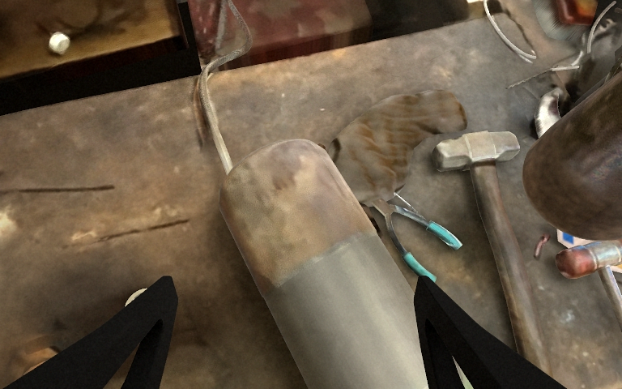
The teal handled pliers at (x=413, y=263) and the sledgehammer at (x=475, y=149) sit about 6.4 inches from each other.
The range from the camera to point (x=334, y=263) is 13.1 inches.
Point (x=309, y=227) lies at a distance from point (x=334, y=263) of about 1.5 inches.
The real-world distance between point (x=458, y=154) and point (x=583, y=109) is approximately 8.2 inches.
